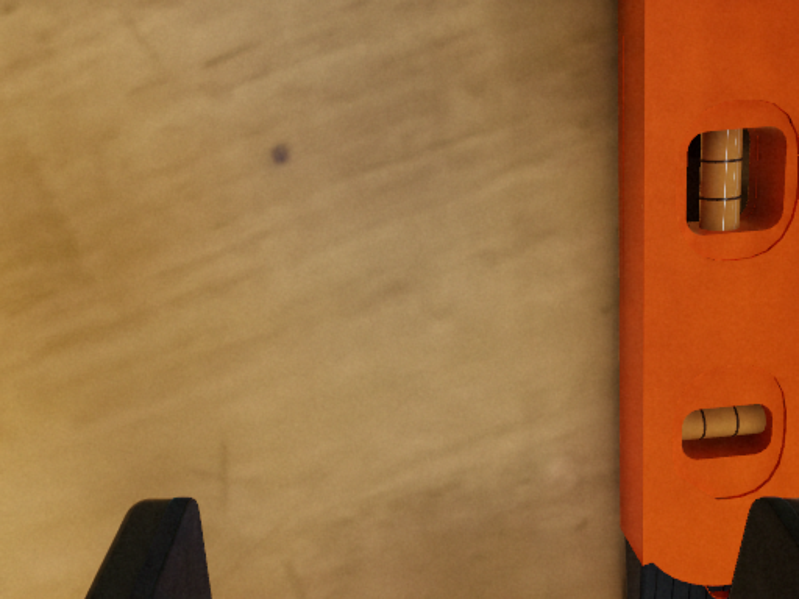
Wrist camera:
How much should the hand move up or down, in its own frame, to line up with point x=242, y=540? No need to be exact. down by 8cm
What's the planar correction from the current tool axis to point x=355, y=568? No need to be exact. left by 2cm and down by 9cm
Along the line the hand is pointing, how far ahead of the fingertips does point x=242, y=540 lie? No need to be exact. 9cm
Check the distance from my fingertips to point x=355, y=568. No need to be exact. 13cm
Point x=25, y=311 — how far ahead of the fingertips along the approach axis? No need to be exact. 10cm
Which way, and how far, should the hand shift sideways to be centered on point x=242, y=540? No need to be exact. left by 5cm
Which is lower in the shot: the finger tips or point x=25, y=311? the finger tips
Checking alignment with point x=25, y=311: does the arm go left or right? left
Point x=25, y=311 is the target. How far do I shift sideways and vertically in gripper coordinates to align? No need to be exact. left by 10cm and down by 2cm
